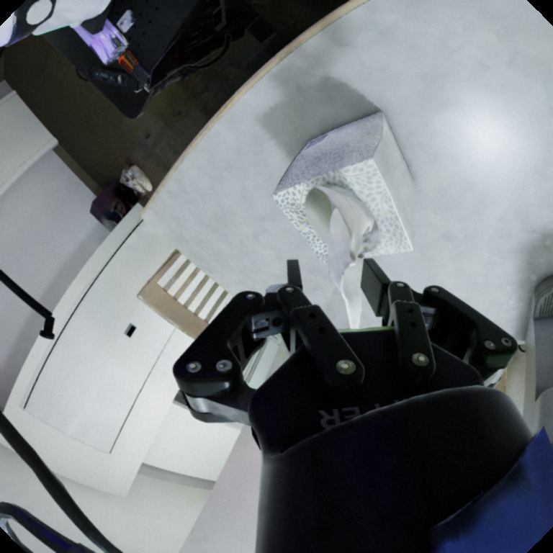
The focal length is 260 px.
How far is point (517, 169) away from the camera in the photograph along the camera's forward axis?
197mm

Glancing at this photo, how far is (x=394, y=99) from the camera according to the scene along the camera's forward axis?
0.722 ft

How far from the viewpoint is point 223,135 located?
1.162 ft

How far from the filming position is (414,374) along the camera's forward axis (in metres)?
0.07

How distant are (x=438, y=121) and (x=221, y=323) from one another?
0.31 metres

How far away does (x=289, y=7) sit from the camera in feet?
1.87

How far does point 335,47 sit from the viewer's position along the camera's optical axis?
0.20m

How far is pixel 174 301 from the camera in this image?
3.486 feet

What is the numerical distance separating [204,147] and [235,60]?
2.769 feet

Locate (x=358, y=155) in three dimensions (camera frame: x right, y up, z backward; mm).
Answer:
(69, 101, -191)

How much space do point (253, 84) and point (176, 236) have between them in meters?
0.51

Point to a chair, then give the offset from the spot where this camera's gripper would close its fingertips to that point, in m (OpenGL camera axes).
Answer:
(168, 307), offset (-0.505, -0.140, -0.879)

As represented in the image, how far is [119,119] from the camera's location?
1.31 meters

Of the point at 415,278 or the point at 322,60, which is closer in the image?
the point at 322,60

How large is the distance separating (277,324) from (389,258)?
37.3 cm

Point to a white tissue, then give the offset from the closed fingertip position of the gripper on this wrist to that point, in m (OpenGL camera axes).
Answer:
(341, 247), offset (0.006, 0.016, 0.005)

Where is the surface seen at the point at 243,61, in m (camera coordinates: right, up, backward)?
(-0.140, 0.921, -0.825)

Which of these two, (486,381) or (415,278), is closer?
(486,381)

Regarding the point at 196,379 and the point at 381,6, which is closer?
the point at 196,379
